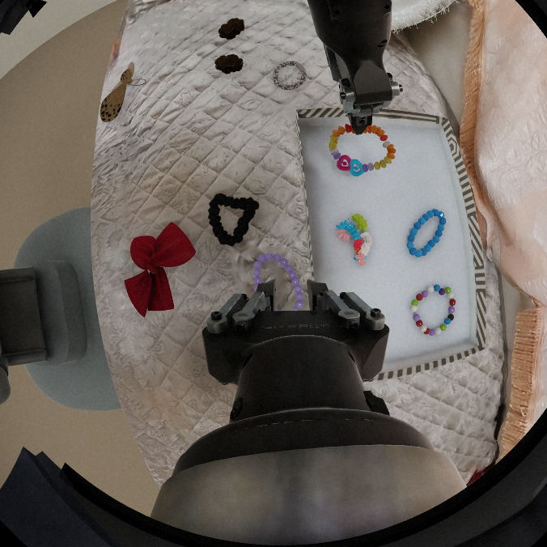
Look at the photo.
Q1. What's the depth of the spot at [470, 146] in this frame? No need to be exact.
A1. 28 centimeters.

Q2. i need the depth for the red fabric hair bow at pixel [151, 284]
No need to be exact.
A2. 30 centimeters.

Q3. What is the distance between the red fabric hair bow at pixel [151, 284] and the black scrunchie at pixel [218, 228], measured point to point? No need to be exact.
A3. 11 centimeters.

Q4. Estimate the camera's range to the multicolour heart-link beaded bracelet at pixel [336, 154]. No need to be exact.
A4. 27 centimeters.

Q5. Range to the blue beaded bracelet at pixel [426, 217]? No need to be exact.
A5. 30 centimeters.

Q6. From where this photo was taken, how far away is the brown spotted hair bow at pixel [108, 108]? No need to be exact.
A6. 32 centimeters.

